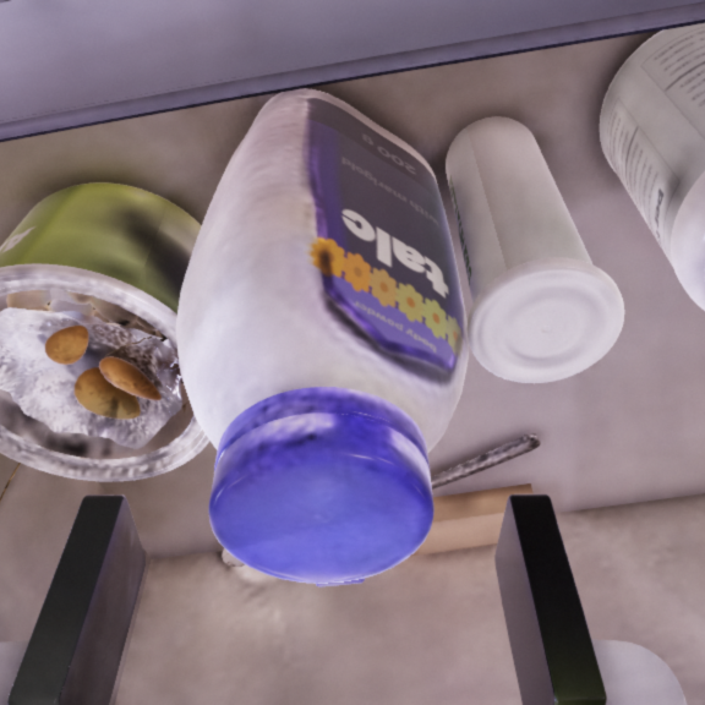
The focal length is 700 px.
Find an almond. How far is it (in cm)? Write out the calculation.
Pixel: (120, 378)
Edge pixels: (99, 363), (160, 393)
Apparent size = √((160 - 99)² + (393 - 363)²) = 68 px
Real size ≈ 2.1 cm
Distance from the camera = focal length · real size / apparent size = 700 · 2.1 / 68 = 21.6 cm
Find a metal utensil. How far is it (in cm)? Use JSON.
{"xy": [520, 444], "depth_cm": 30.6}
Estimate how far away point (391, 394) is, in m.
0.13
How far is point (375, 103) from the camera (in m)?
0.21
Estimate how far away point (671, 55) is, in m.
0.18
